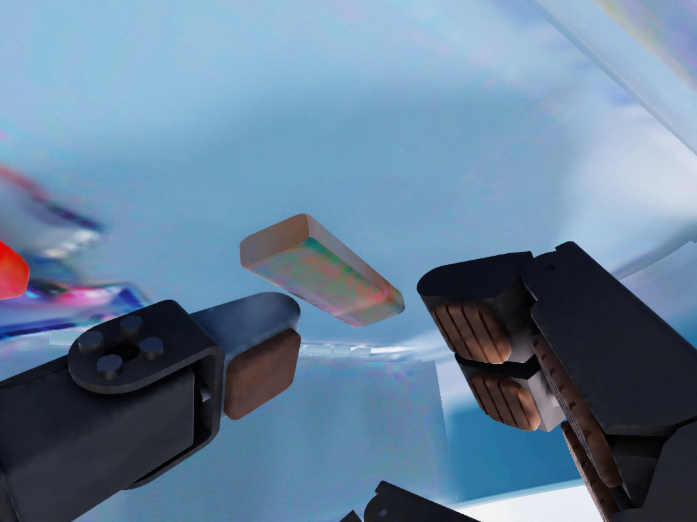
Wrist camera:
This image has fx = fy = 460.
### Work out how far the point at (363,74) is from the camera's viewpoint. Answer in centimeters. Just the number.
6.6

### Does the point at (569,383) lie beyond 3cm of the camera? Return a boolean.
true

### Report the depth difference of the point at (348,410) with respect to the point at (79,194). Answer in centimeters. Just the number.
10.0

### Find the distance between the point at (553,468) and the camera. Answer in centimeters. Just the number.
16.9

